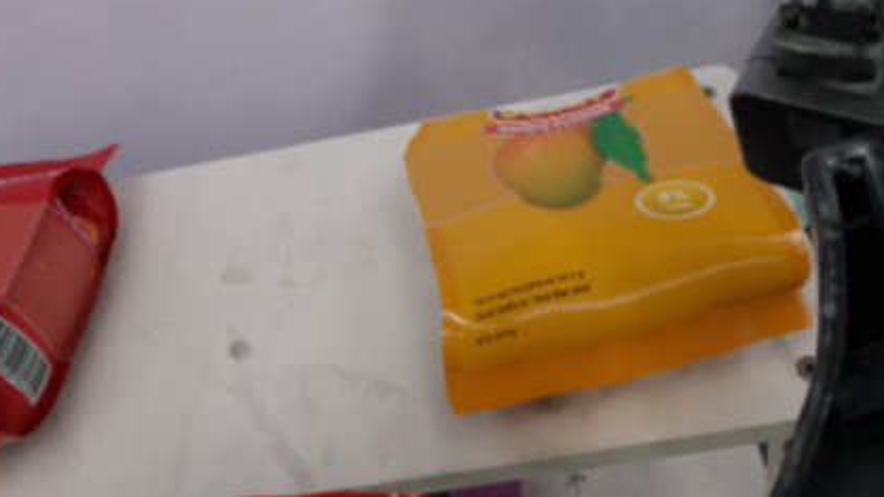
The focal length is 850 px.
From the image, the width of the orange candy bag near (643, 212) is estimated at 13 cm.
